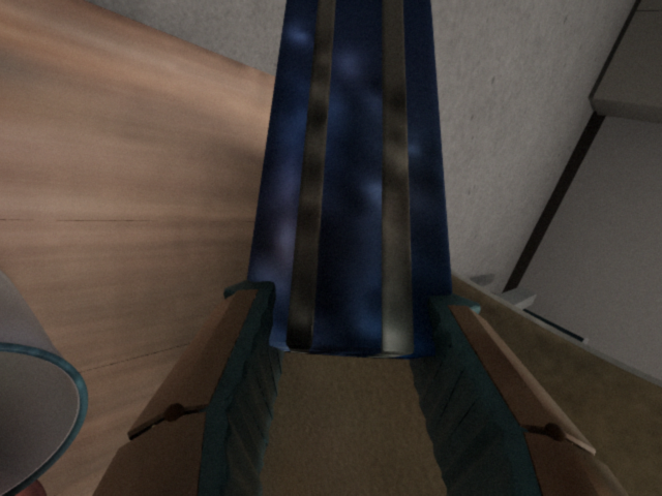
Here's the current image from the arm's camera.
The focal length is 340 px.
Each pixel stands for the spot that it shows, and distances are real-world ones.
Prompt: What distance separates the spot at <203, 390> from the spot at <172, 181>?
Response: 0.268 meters.

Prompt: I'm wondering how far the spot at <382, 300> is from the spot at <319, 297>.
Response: 0.016 meters.

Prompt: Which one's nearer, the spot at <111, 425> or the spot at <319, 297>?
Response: The spot at <319, 297>.

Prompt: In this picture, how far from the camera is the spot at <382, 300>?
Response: 0.089 meters.

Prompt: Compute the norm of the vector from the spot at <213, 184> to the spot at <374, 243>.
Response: 0.260 meters.

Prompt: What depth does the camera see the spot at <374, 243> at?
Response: 0.095 meters.

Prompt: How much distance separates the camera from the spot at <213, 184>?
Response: 0.317 meters.

